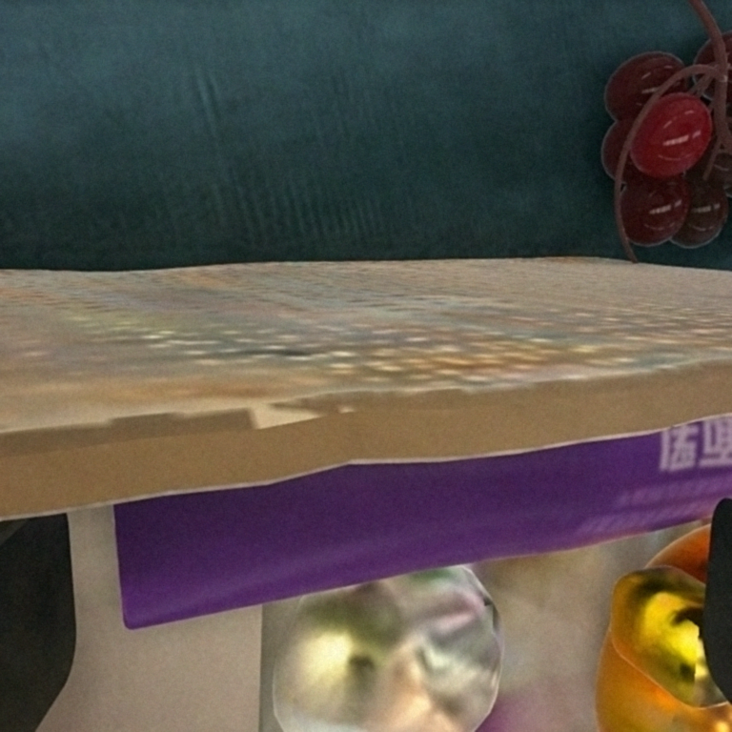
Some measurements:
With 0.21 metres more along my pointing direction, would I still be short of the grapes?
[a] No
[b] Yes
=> [a] No
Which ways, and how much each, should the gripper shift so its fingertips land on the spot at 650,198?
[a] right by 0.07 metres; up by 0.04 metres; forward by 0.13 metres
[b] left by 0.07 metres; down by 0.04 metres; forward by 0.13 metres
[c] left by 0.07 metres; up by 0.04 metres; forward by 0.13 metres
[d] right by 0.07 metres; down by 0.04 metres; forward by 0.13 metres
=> [a] right by 0.07 metres; up by 0.04 metres; forward by 0.13 metres
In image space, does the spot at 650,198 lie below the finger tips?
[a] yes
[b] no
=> [b] no
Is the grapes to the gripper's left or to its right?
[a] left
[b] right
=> [b] right
